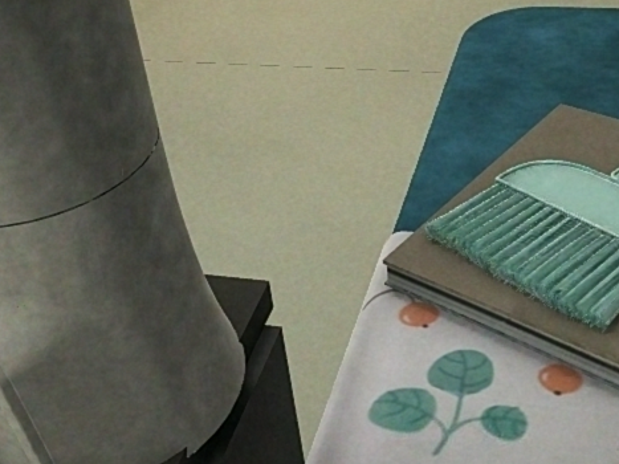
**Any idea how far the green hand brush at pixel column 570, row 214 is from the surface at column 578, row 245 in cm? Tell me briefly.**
Straight line: 3 centimetres.

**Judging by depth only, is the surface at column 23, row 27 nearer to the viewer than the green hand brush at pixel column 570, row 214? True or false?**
True

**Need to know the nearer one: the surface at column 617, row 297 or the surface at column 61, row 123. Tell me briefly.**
The surface at column 61, row 123 is nearer the lens.

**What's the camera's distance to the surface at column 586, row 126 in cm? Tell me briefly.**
About 62 centimetres.

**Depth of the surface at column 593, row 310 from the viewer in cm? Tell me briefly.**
About 46 centimetres from the camera.

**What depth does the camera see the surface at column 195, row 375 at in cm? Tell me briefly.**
44 centimetres, roughly.

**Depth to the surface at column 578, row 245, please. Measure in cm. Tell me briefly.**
Around 50 centimetres.

